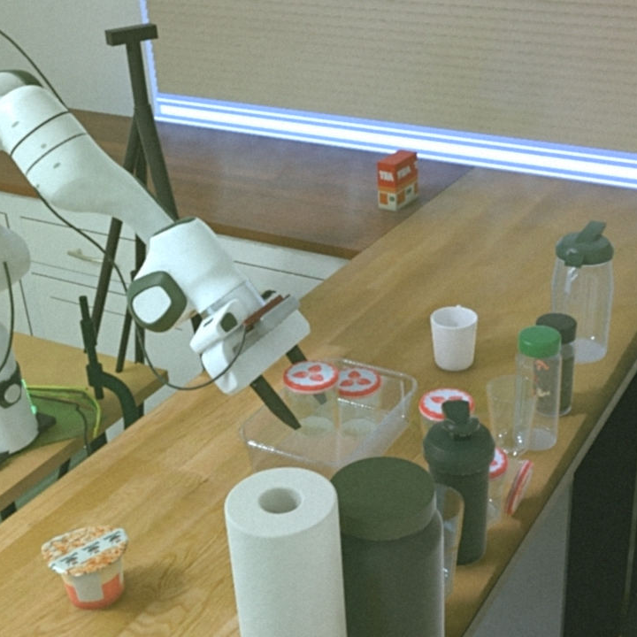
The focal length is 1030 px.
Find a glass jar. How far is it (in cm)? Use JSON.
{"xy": [322, 425], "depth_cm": 150.0}
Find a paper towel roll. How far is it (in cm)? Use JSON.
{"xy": [274, 601], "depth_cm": 102.9}
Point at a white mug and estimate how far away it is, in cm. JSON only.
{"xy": [460, 349], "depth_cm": 178.1}
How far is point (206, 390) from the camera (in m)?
1.773
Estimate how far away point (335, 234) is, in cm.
237.2
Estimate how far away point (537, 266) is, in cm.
218.6
